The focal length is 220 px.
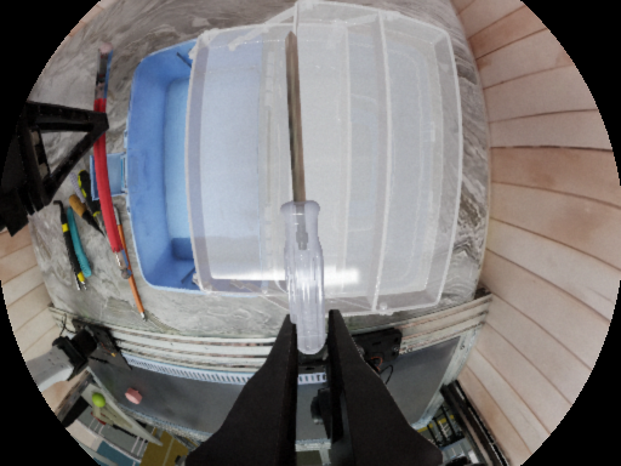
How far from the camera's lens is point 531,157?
196 mm

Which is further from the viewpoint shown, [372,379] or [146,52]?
[146,52]

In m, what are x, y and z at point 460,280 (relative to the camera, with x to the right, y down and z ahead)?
(0.253, 0.081, 0.298)

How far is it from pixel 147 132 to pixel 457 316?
0.557 meters

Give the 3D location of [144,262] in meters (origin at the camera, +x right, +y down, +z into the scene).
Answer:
(-0.191, 0.034, 0.197)

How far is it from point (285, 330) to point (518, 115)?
1.432ft

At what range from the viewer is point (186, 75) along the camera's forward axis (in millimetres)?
193

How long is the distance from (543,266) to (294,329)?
1.278 feet

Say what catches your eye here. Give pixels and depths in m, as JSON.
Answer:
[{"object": "clear handled screwdriver", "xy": [311, 299], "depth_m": 0.081}, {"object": "teal utility knife", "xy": [86, 273], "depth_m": 0.247}, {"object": "orange handled screwdriver", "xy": [74, 200], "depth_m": 0.209}]

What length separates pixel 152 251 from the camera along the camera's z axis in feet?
0.695

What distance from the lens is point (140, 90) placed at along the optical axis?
0.488 ft

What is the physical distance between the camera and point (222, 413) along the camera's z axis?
379 mm

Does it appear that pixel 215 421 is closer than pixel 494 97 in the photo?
No

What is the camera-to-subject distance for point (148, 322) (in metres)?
0.296

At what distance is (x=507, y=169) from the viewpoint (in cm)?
25.5

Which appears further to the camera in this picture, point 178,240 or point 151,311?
point 151,311

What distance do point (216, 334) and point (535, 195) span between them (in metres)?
0.565

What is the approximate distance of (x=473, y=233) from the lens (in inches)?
10.80
